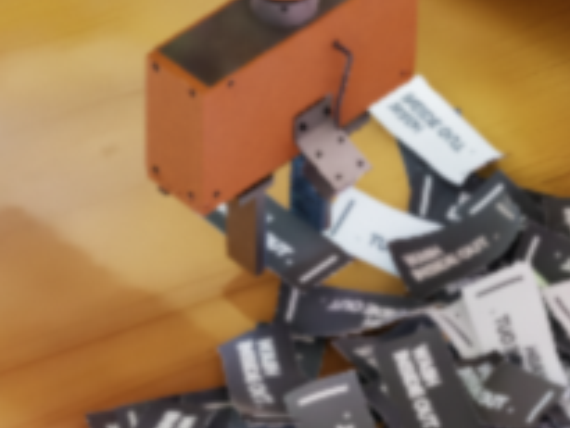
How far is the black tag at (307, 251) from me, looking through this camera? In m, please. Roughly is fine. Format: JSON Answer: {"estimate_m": 3.0}
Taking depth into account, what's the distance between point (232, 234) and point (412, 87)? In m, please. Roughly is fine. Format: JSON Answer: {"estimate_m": 0.2}
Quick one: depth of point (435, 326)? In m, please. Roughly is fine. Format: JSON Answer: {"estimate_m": 3.0}
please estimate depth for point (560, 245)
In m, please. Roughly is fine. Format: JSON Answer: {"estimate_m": 3.1}
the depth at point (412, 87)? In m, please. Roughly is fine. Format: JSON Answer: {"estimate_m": 3.2}
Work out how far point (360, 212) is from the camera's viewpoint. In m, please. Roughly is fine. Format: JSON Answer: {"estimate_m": 3.1}
